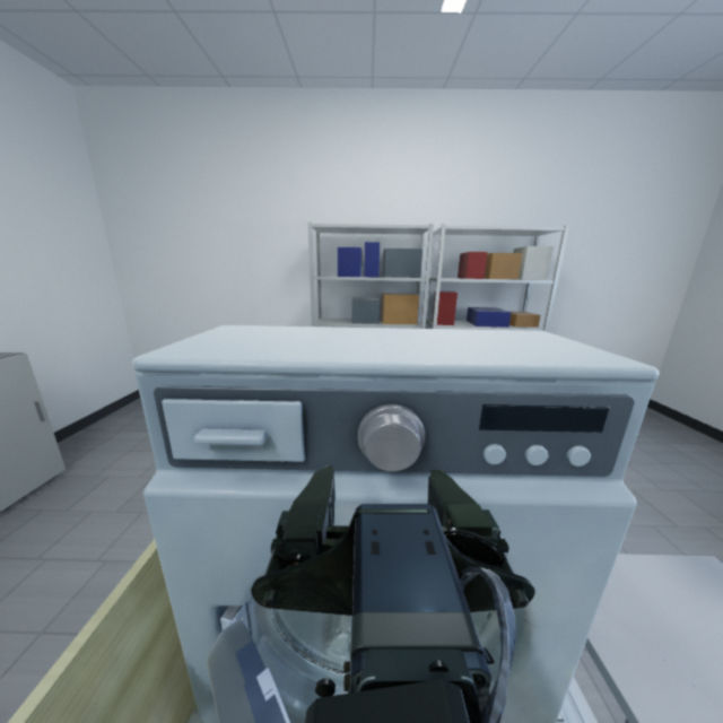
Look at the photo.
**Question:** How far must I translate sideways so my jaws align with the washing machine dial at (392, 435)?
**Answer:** Around 10 mm right.

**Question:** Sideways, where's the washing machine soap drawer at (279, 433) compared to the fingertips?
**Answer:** Close to 71 mm left.

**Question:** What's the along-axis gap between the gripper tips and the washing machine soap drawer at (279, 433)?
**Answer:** 46 mm.

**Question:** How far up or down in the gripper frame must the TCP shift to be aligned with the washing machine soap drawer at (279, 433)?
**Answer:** Nudge it 5 mm up.

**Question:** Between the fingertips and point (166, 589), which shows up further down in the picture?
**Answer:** Point (166, 589) is further down in the picture.

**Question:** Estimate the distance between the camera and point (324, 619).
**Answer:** Around 359 mm.

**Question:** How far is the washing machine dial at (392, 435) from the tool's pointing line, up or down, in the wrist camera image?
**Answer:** I'd say 12 mm up.

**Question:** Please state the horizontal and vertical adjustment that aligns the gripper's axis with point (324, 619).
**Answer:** Shift 57 mm left and 292 mm down.

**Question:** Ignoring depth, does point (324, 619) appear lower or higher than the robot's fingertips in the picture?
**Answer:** In the picture, point (324, 619) appears lower than the robot's fingertips.

